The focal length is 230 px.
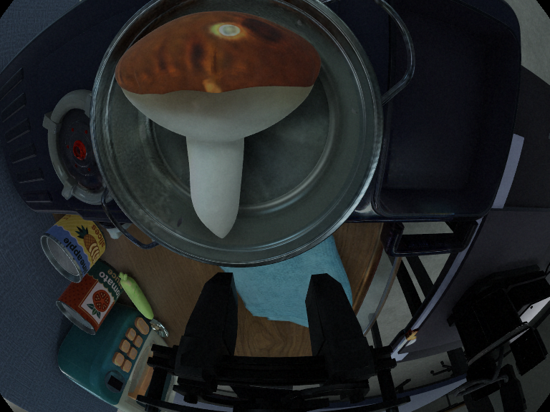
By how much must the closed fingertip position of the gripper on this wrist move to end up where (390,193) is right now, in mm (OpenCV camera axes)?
(79, -52, 32)

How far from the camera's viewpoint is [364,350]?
0.067m

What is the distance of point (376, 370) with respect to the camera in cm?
6.8

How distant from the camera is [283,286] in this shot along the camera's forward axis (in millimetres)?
213

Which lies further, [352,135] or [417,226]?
[417,226]

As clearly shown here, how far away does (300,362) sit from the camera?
74 millimetres

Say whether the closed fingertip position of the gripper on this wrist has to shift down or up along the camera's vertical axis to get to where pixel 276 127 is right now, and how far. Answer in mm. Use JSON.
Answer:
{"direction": "up", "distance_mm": 76}

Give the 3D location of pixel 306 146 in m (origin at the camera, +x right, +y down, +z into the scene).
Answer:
(0.013, -0.025, 0.094)

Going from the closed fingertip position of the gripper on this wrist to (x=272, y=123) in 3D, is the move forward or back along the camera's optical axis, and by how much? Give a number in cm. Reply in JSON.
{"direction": "back", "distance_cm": 4.9}

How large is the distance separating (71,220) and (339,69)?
276 mm

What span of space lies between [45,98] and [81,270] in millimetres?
171

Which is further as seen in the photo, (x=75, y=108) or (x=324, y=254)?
(x=324, y=254)

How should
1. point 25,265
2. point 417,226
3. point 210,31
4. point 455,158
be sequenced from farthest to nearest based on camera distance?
point 417,226
point 25,265
point 455,158
point 210,31

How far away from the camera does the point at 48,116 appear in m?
0.091

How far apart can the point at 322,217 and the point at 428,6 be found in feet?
0.445

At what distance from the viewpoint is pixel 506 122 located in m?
0.087

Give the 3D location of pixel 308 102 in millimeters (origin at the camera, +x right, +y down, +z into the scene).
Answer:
(13, -41, 85)

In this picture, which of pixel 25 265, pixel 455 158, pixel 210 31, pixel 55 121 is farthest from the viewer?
pixel 25 265

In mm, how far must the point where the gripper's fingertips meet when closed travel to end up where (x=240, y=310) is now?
171

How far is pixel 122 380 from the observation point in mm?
200

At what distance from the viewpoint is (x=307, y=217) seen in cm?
8.8

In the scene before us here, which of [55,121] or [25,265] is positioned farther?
[25,265]

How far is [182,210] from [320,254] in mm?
125

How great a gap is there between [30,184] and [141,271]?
165 millimetres

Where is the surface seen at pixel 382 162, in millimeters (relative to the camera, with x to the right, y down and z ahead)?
(54, -22, 107)

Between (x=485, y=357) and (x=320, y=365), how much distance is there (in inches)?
10.43

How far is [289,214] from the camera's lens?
98 mm
